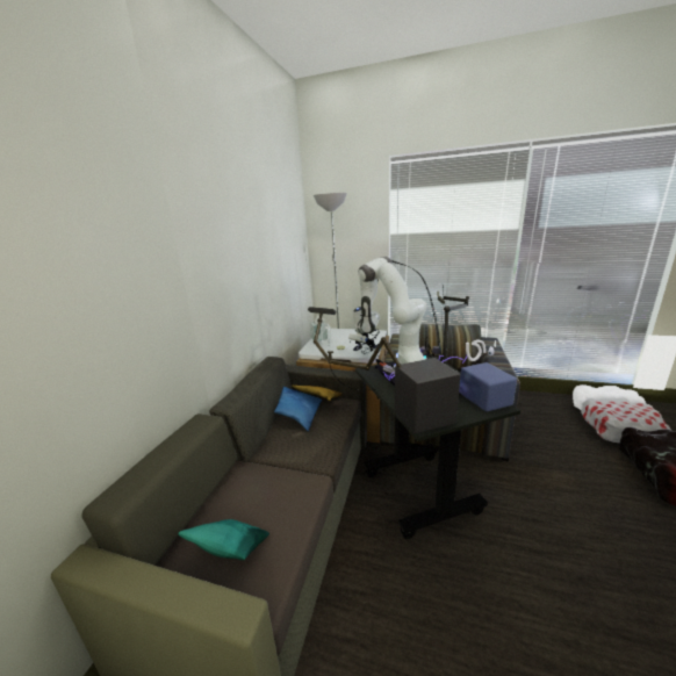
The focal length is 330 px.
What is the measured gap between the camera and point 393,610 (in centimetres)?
148.7

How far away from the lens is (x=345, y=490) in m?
1.979

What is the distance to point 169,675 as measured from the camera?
3.411 feet

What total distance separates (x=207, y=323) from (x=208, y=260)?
339mm

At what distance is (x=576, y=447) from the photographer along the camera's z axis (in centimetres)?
242.2

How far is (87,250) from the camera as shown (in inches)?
43.54

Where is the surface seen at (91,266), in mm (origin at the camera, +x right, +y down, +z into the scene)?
(-871, -253, 1121)

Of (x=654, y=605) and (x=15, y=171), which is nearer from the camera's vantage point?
(x=15, y=171)

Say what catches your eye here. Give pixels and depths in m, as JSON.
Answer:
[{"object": "blue cushion", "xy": [286, 404], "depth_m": 2.021}, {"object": "teal cushion", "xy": [239, 547], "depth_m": 1.145}, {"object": "dark grey box", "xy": [414, 402], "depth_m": 1.409}, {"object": "white bag", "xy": [611, 410], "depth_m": 2.485}, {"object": "blue box", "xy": [493, 389], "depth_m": 1.545}]

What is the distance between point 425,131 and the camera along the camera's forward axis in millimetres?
2621

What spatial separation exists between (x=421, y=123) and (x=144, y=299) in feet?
8.090

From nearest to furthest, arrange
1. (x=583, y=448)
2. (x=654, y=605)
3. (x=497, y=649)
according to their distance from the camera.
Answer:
(x=497, y=649) → (x=654, y=605) → (x=583, y=448)

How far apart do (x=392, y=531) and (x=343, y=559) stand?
12.28 inches

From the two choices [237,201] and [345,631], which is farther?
[237,201]

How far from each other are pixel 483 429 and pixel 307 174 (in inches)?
99.92

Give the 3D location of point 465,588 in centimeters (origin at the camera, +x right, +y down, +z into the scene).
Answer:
(58.5, 115.5, 156.7)

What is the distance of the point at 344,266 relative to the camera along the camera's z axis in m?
3.172

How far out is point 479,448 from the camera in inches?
92.13
